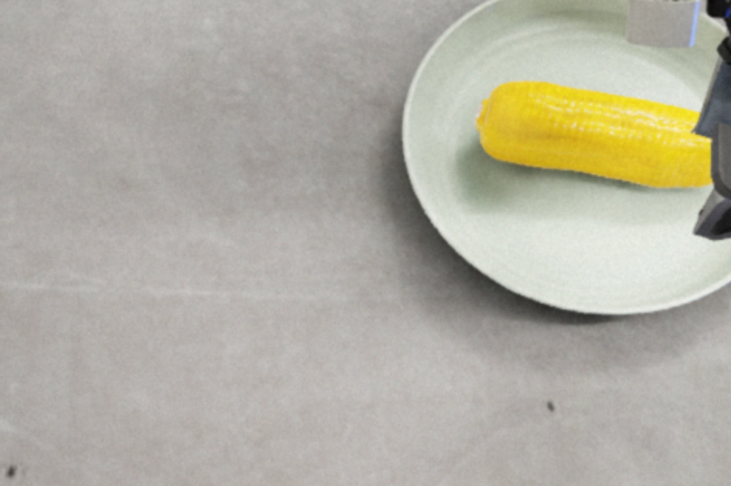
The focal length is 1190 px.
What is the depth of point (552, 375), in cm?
56.0
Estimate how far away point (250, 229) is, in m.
0.582
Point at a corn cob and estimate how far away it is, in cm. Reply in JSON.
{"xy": [531, 116], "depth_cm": 57.0}
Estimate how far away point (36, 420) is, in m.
0.532
